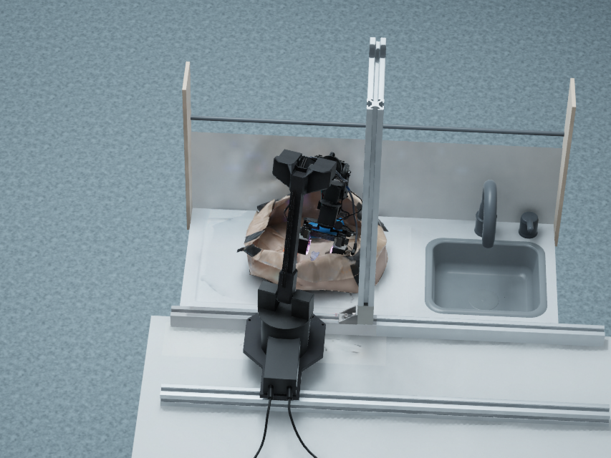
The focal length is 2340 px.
What's the camera depth reading for the spot at pixel (557, 387) (m)? Number only.
4.3
What's the camera depth reading for the spot at pixel (504, 154) (m)? Number only.
4.5
What's the camera depth reading for the spot at pixel (516, 216) (m)? Number only.
4.6
What's the camera depth reading for the tap knob at (531, 218) (m)? Number only.
4.6
What's the camera depth reading for the spot at pixel (264, 457) (m)? Number only.
4.2
